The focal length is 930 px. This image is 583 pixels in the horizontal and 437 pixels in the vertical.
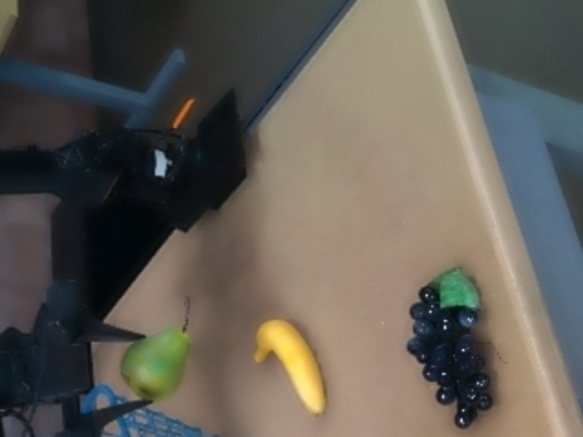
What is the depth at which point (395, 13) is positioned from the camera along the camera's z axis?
3.439 feet

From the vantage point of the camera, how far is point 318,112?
3.745 ft

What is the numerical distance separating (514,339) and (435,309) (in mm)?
71

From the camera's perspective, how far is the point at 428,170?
950mm

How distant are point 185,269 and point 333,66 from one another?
1.319 feet

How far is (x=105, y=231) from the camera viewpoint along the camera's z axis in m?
1.865

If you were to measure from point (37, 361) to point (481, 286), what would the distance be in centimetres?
41.9

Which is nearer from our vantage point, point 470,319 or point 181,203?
point 470,319

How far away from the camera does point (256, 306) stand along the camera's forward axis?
1181mm

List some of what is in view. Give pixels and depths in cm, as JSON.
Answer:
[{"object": "green pear", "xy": [158, 370], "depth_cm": 93.0}, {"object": "yellow banana", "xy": [275, 335], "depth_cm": 106.2}, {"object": "dark grapes", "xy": [437, 311], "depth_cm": 82.4}]

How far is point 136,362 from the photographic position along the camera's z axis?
93.4cm

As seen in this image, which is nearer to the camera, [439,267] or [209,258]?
[439,267]

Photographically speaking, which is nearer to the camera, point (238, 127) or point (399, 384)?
point (399, 384)

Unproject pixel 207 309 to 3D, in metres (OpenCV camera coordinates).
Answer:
(-0.117, 0.127, 1.290)

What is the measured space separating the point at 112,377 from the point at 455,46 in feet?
2.738

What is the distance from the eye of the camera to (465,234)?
887 millimetres

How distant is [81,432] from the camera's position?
0.881 m

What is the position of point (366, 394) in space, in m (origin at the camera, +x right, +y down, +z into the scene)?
(0.078, 0.182, 0.963)
